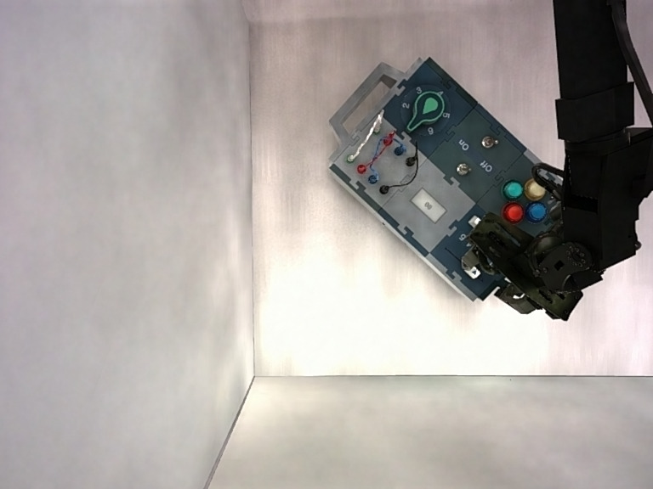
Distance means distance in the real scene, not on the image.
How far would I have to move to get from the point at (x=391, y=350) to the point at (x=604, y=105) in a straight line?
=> 49.8 cm
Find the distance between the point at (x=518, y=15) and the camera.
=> Depth: 64.6 cm.
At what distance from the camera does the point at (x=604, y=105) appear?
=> The depth is 29.6 cm.
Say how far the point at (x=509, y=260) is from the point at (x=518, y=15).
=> It's about 45.6 cm.
